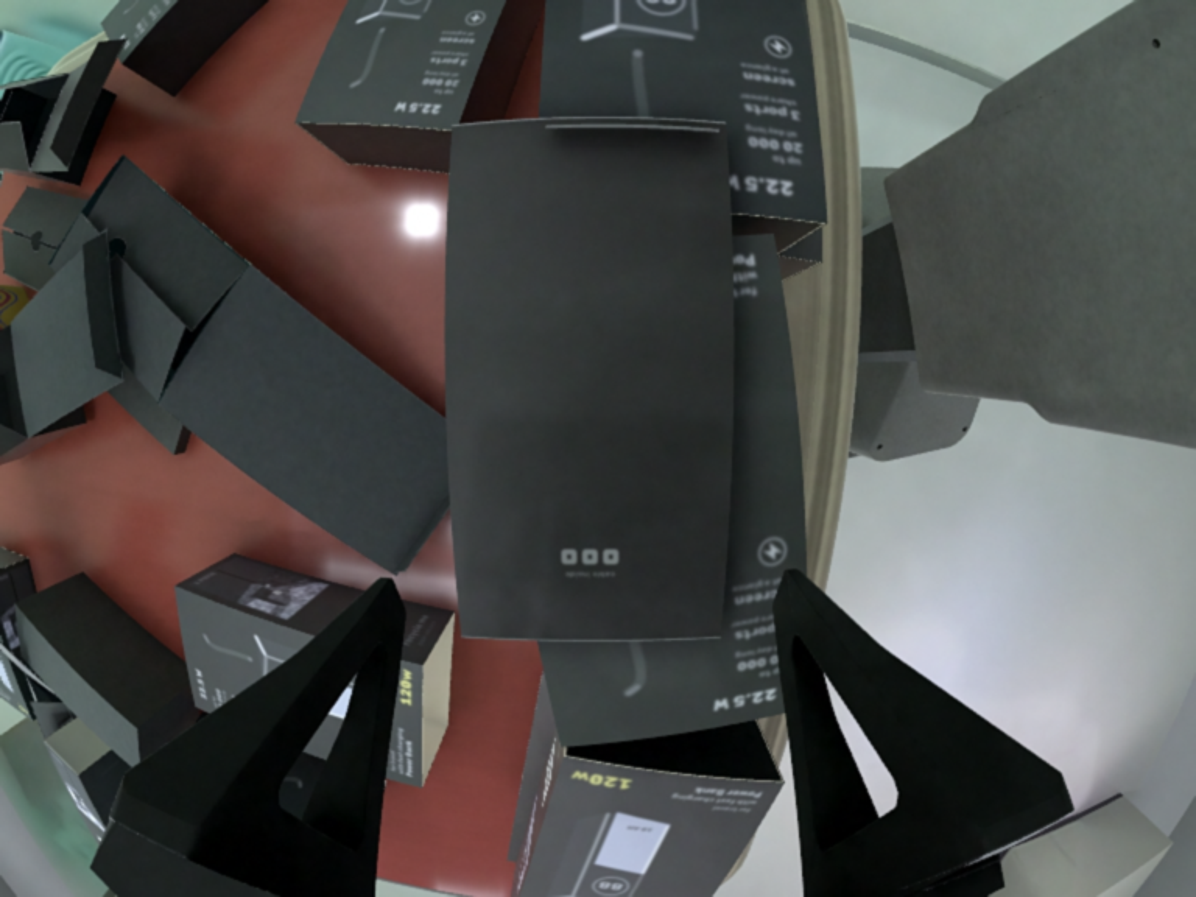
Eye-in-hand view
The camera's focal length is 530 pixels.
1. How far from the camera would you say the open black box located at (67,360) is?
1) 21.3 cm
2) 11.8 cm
1
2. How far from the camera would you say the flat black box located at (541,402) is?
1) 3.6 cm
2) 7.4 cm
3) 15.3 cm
3
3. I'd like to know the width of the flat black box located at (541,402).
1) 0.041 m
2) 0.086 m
2
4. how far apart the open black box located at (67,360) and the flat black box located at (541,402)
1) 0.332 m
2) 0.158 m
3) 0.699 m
1
